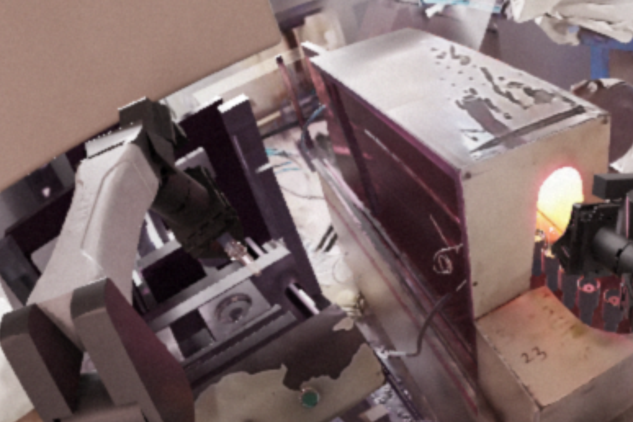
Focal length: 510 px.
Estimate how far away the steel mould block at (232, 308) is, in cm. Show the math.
Actual size ≈ 10.0 cm
Endpoints: (207, 324), (259, 293)
Apparent size = √((259 - 207)² + (324 - 293)²) = 61 px
Distance from the camera = focal length × actual size / apparent size = 510 × 10.0 / 61 = 83.6 cm
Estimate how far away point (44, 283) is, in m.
0.31
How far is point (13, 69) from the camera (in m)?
0.54
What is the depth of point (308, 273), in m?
1.16
